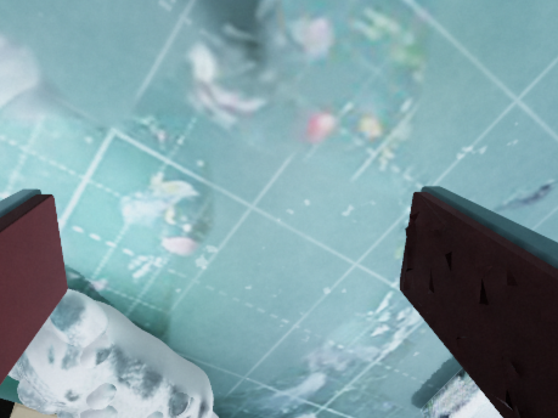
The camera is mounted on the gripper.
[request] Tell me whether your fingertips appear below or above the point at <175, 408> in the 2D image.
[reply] Above
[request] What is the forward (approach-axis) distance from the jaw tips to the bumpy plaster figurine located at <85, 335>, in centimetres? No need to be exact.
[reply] Approx. 4 centimetres
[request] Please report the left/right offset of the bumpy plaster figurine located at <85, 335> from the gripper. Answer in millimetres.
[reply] 47 millimetres to the left
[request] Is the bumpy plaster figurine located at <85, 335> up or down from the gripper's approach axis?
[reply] Down
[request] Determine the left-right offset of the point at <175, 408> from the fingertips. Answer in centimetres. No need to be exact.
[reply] 2 centimetres to the left
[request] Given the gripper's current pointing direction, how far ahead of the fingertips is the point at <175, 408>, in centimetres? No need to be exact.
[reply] Approx. 4 centimetres
